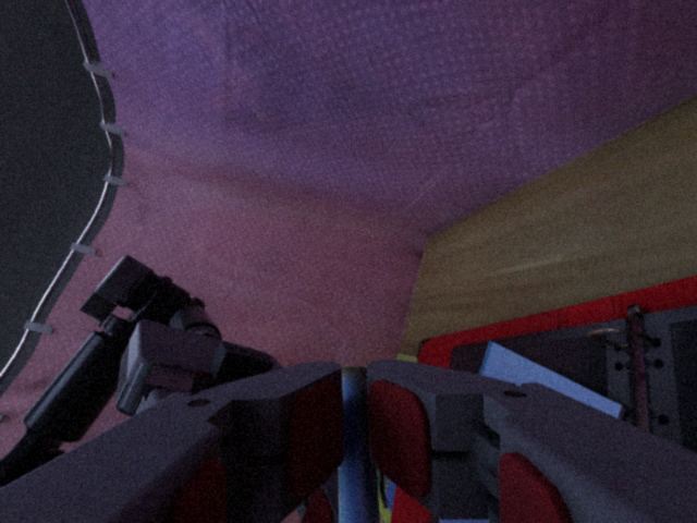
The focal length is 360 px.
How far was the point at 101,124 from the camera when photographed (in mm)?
547

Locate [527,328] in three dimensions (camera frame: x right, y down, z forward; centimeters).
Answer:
(16.3, 6.1, 32.8)

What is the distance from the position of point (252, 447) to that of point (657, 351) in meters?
0.23

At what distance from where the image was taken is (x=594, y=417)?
3.07 inches

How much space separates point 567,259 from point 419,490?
281mm

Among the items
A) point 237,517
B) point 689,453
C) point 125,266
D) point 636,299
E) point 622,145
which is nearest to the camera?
point 689,453

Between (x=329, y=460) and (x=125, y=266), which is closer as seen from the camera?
(x=329, y=460)

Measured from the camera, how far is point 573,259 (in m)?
0.31

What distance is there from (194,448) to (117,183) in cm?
67.0

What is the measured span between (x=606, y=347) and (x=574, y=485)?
0.23 meters

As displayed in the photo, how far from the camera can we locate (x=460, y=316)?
46.4 cm

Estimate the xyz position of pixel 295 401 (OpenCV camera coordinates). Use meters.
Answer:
(-0.016, 0.042, 0.107)

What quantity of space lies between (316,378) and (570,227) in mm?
303

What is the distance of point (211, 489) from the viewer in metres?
0.07

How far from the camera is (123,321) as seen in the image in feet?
1.46

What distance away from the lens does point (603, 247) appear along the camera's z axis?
0.28 meters

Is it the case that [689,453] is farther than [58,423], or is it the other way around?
[58,423]

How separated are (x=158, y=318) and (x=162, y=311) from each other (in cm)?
1.3

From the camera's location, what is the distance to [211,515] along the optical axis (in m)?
0.07

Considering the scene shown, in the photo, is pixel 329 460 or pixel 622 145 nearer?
pixel 329 460

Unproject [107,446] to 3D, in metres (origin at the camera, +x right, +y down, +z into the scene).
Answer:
(-0.048, 0.036, 0.071)

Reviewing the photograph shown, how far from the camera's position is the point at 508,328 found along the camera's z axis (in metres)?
0.35

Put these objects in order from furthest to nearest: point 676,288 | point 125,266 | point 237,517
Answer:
point 125,266 > point 676,288 > point 237,517
